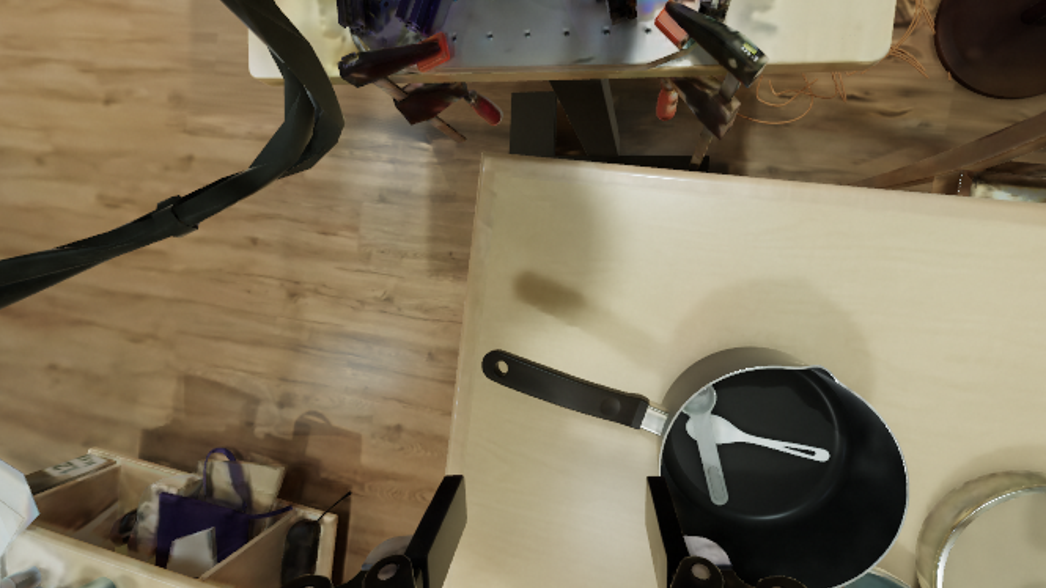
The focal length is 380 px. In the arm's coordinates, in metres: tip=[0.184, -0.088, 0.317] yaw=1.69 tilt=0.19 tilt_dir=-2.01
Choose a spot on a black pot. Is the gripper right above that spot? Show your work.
Black pot: at (861, 508)
Going straight down, the gripper lands at: (612, 339)
Offset right in the image ≈ 0.240 m
Offset up in the image ≈ -0.146 m
Image right, in the arm's axes = (cos(yaw), sin(yaw)) = (cos(1.69), sin(1.69)) = (-0.119, 0.993)
Image up, in the arm's axes = (-sin(yaw), cos(yaw)) = (-0.993, -0.119)
Move = offset right × image right + offset up × image up = 0.240 × (-0.119, 0.993) + (-0.146) × (-0.993, -0.119) = (0.116, 0.256) m
Goal = tip + move = (0.184, -0.088) + (0.116, 0.256) = (0.300, 0.168) m
Length of the move = √(0.116² + 0.256²) = 0.281 m
Lined up (within 0.02 m)? 0.281 ≥ 0.02, so no
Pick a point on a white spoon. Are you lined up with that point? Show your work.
White spoon: at (724, 429)
Going straight down, the gripper lands at: (612, 339)
Offset right in the image ≈ 0.124 m
Offset up in the image ≈ -0.096 m
Image right, in the arm's axes = (cos(yaw), sin(yaw)) = (cos(1.69), sin(1.69)) = (-0.119, 0.993)
Image up, in the arm's axes = (-sin(yaw), cos(yaw)) = (-0.993, -0.119)
Move = offset right × image right + offset up × image up = 0.124 × (-0.119, 0.993) + (-0.096) × (-0.993, -0.119) = (0.081, 0.135) m
Goal = tip + move = (0.184, -0.088) + (0.081, 0.135) = (0.265, 0.047) m
Length of the move = √(0.081² + 0.135²) = 0.157 m
Lined up (within 0.02 m)? 0.157 ≥ 0.02, so no
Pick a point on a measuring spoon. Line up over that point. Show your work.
Measuring spoon: at (700, 411)
Going straight down, the gripper lands at: (612, 339)
Offset right in the image ≈ 0.098 m
Offset up in the image ≈ -0.073 m
Image right, in the arm's axes = (cos(yaw), sin(yaw)) = (cos(1.69), sin(1.69)) = (-0.119, 0.993)
Image up, in the arm's axes = (-sin(yaw), cos(yaw)) = (-0.993, -0.119)
Move = offset right × image right + offset up × image up = 0.098 × (-0.119, 0.993) + (-0.073) × (-0.993, -0.119) = (0.061, 0.106) m
Goal = tip + move = (0.184, -0.088) + (0.061, 0.106) = (0.245, 0.018) m
Length of the move = √(0.061² + 0.106²) = 0.122 m
Lined up to begin with (within 0.02 m)? 0.122 ≥ 0.02, so no
